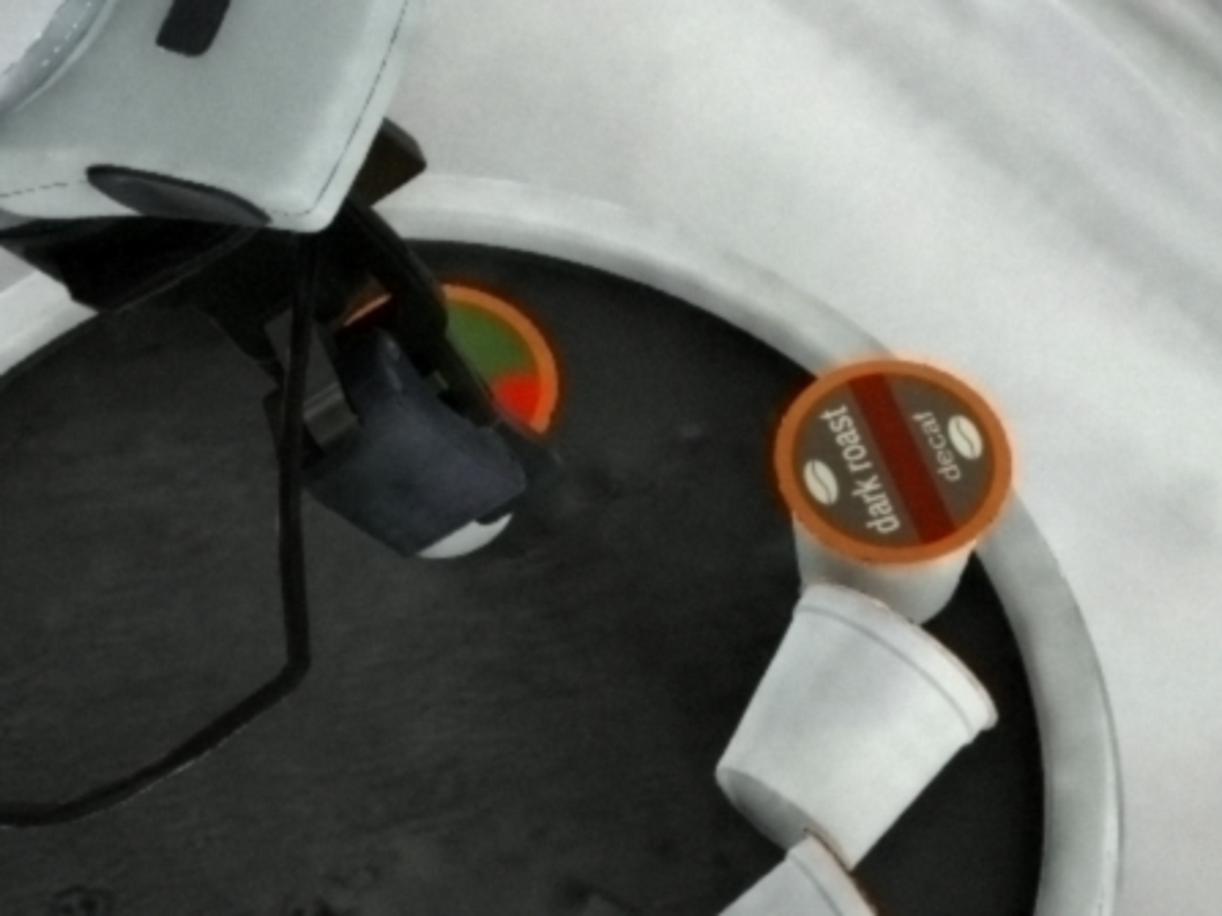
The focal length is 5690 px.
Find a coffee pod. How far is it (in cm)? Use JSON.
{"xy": [930, 449], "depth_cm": 120.7}
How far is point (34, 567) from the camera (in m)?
1.230
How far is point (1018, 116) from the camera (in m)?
1.508
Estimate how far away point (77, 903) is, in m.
1.185
